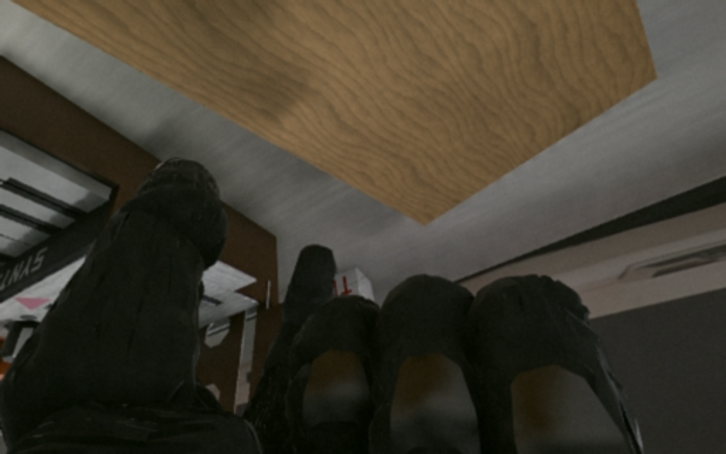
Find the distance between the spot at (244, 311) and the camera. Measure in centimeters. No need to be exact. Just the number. 32
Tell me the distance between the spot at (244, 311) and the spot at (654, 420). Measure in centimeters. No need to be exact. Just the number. 45
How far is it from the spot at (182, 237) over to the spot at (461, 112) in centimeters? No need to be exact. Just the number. 15
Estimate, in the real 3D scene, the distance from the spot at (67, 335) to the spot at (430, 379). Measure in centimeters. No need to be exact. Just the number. 4
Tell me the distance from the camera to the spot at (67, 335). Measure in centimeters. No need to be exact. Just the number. 4
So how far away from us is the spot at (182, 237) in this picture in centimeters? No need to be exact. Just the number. 7
